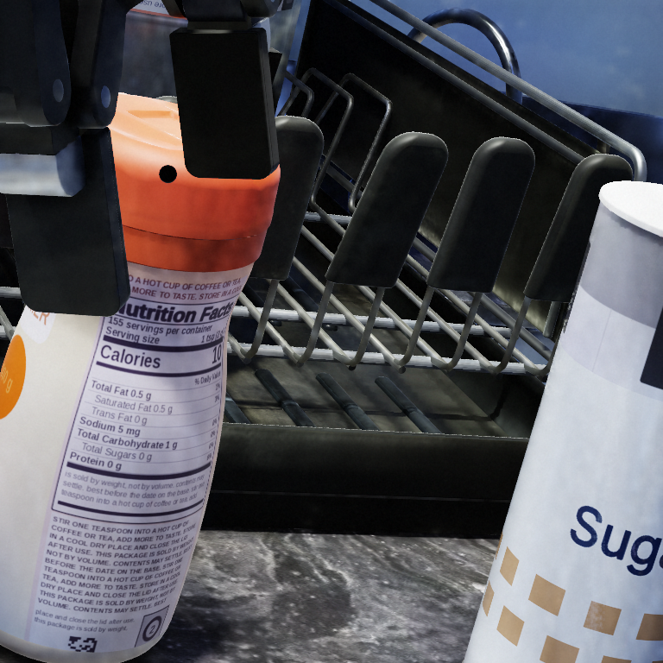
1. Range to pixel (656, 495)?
56.9 cm
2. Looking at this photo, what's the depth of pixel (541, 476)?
59.0 cm
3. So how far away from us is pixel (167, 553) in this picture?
56.9 cm
